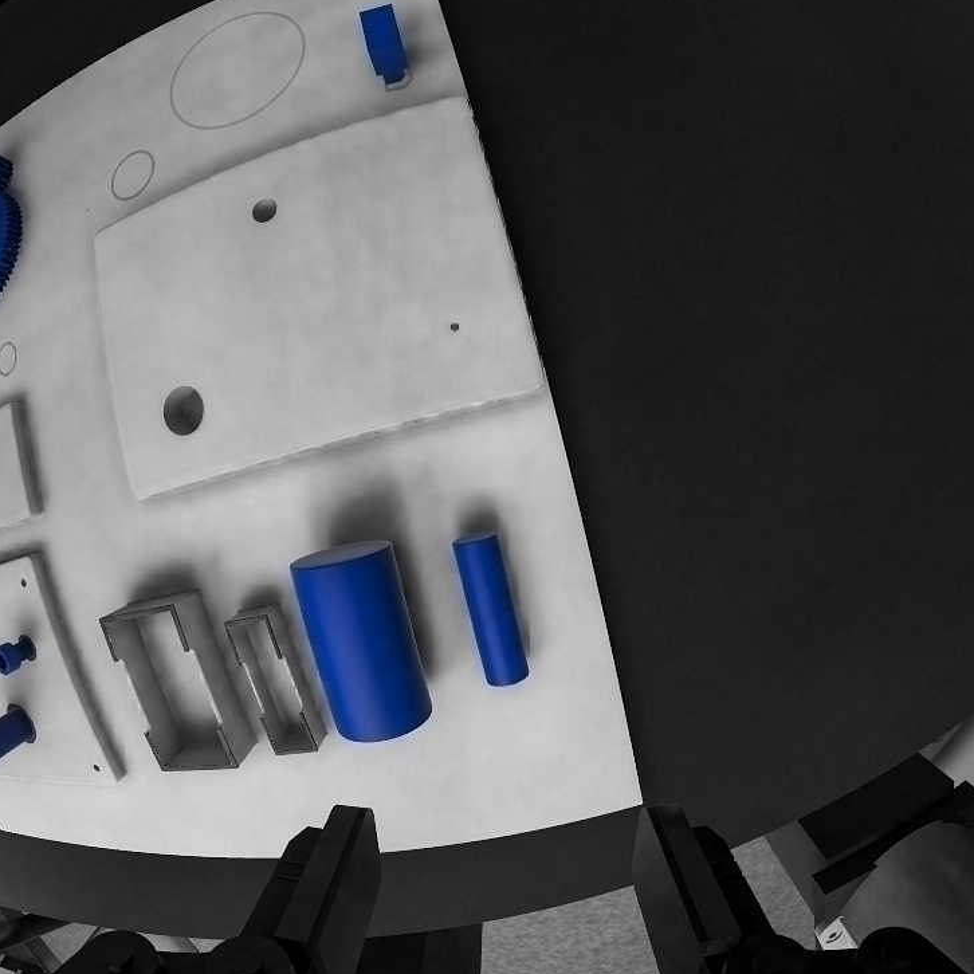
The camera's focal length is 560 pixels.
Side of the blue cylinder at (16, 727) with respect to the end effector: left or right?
Left.
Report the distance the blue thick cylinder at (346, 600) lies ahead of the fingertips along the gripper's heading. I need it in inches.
2.6 inches.
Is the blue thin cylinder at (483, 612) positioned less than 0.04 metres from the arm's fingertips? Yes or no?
No.
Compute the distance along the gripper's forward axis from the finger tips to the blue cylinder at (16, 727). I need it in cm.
8.0 centimetres.
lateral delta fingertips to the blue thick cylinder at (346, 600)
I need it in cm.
Left by 4.5 centimetres.
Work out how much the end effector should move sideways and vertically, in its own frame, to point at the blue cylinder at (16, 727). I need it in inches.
Left by 9.0 inches / down by 2.2 inches.
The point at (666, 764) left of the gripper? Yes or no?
No.
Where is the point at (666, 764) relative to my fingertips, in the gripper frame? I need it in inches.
Right by 2.6 inches / down by 2.1 inches / forward by 4.1 inches.
